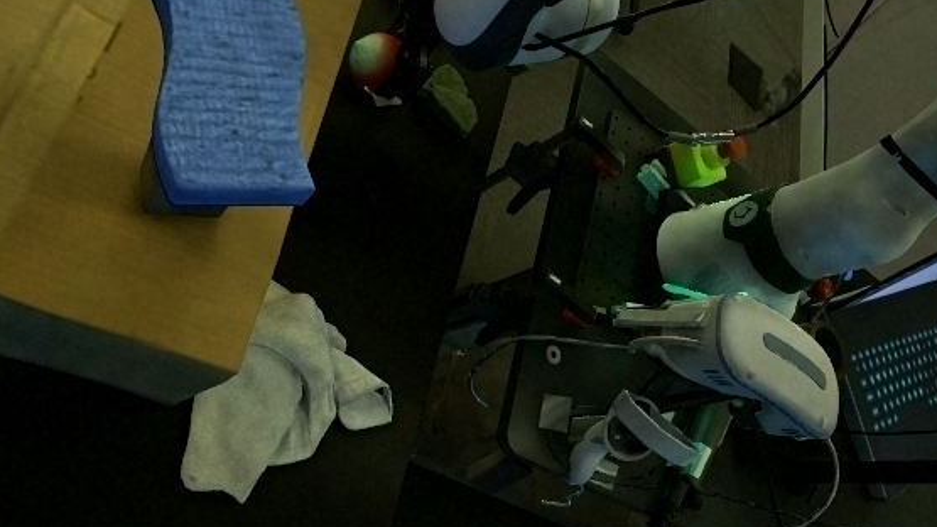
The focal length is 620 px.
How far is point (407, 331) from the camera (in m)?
0.77
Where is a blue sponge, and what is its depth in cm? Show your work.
Position in the image: (232, 92)
Opposite edges: (160, 84), (303, 79)
Span in the image = √((303 − 160)² + (84 − 79)²) = 143 px
Physical span ≈ 6.6 cm
Distance from the camera = focal length × physical span / span in the image = 620 × 6.6 / 143 = 28.6 cm
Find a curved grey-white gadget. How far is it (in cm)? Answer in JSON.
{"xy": [639, 434], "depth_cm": 58.5}
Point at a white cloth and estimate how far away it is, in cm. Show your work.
Position in the image: (254, 414)
Opposite edges: (182, 479), (344, 339)
Span in the image = √((344 − 182)² + (479 − 339)²) = 214 px
Physical span ≈ 22.2 cm
Distance from the camera = focal length × physical span / span in the image = 620 × 22.2 / 214 = 64.3 cm
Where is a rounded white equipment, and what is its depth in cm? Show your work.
Position in the image: (728, 326)
Opposite edges: (714, 390), (769, 307)
Span in the image = √((769 − 714)² + (390 − 307)²) = 100 px
Physical span ≈ 9.3 cm
Distance from the camera = focal length × physical span / span in the image = 620 × 9.3 / 100 = 57.7 cm
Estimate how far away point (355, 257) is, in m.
0.76
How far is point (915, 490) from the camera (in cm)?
107.6
